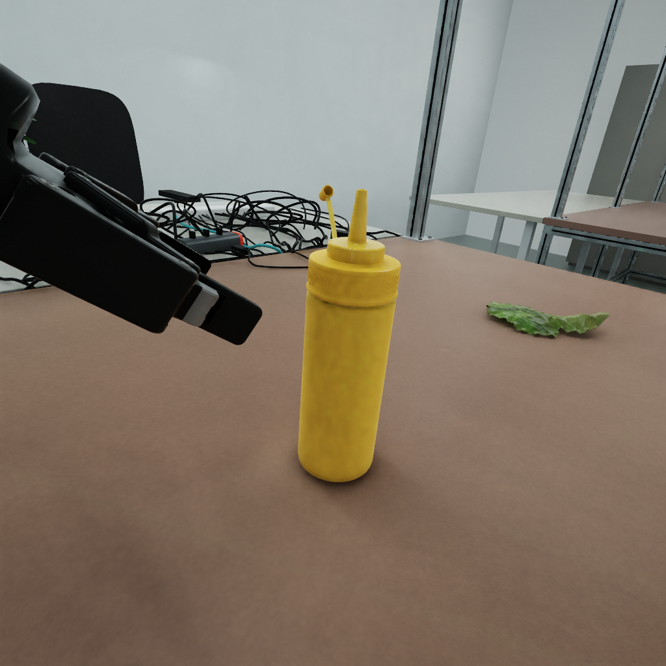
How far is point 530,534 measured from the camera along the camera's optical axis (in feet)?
0.946

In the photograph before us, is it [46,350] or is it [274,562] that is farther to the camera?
[46,350]

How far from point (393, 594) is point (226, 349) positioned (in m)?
0.334

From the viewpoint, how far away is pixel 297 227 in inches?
50.40

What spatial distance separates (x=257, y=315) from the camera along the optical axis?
203 millimetres

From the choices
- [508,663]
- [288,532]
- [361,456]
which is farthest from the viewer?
[361,456]

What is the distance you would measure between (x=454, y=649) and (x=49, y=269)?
25.4cm

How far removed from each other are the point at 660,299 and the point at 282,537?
0.921m

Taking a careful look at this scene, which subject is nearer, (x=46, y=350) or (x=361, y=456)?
(x=361, y=456)

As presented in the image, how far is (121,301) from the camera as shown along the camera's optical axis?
0.476 ft

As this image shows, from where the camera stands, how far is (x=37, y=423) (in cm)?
35.5

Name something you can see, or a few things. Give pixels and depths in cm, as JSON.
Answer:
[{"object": "green lettuce leaf", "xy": [532, 317], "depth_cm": 64.4}, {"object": "yellow squeeze bottle", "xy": [339, 430], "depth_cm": 29.7}]

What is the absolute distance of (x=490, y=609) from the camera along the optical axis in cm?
23.9

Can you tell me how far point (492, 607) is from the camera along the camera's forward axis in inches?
9.44

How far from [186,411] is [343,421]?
170 millimetres

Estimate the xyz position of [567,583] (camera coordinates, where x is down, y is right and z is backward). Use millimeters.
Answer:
(153, 143, -257)

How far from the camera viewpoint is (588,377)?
510 millimetres

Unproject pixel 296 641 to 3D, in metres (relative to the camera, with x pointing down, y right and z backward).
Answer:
(0.158, -0.019, -0.216)
